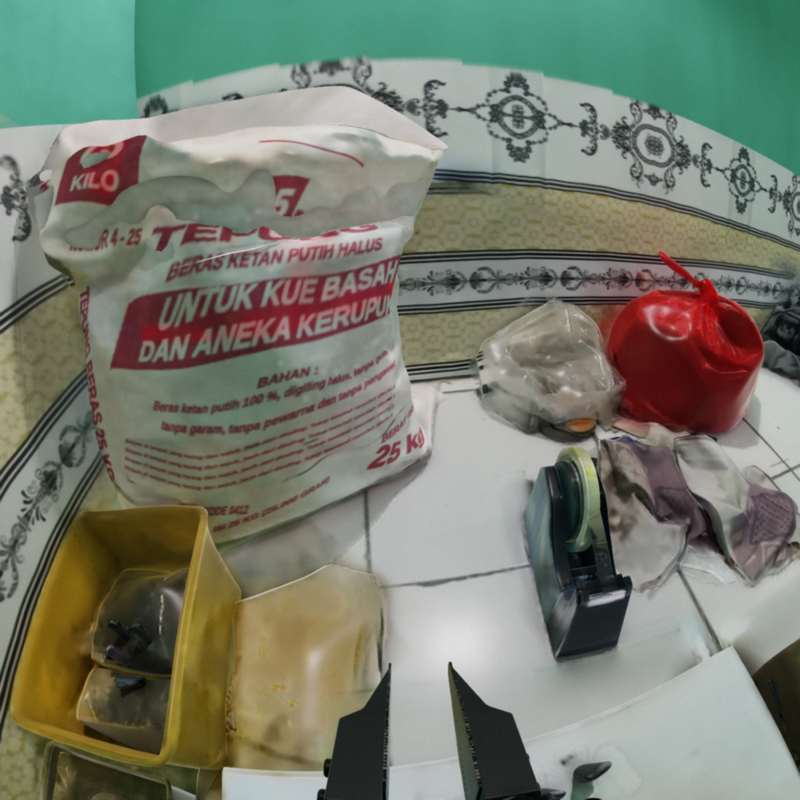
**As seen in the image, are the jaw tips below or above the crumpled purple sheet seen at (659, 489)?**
below

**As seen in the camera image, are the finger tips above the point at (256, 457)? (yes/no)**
no

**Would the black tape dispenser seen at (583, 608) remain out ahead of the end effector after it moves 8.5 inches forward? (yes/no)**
no

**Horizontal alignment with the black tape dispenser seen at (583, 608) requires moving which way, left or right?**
right

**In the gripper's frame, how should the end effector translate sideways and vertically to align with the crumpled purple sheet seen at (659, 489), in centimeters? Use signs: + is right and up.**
[29.1, -1.6]

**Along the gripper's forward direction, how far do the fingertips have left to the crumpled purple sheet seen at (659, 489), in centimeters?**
27.3

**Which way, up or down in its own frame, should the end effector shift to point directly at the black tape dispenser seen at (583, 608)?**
down

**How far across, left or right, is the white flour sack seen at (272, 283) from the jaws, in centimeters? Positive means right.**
-9.0

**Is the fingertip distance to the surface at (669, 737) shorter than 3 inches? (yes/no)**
no

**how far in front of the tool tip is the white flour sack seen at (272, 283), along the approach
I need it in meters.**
0.136

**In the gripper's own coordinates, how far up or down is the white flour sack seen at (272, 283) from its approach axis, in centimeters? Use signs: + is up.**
16.3

